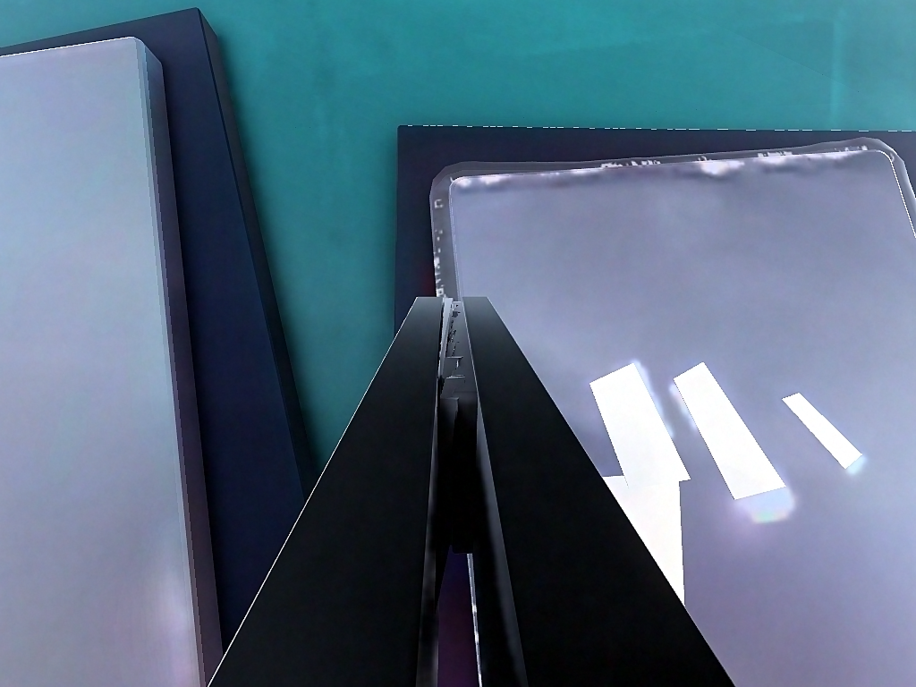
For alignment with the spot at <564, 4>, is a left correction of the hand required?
No
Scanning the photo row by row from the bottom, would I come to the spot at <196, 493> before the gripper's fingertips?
Yes.
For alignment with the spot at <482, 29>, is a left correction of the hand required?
No
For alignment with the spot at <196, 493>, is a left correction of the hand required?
Yes
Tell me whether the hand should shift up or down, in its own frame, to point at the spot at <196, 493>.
Move the gripper down.
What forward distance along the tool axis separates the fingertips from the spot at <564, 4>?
That'd be 20 cm.
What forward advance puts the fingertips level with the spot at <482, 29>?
Approximately 18 cm.
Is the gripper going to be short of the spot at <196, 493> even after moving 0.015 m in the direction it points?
Yes
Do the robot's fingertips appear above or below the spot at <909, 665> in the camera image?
The robot's fingertips appear above the spot at <909, 665> in the camera image.
